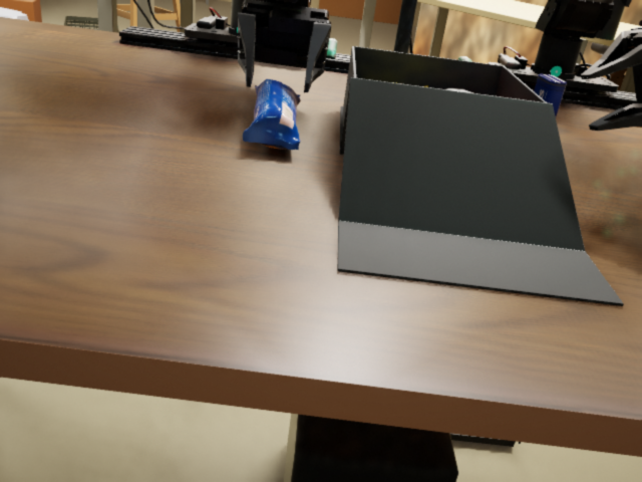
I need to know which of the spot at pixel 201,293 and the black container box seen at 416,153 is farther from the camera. black container box seen at 416,153
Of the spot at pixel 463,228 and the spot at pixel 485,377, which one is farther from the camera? spot at pixel 463,228
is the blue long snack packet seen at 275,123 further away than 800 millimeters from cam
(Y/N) N
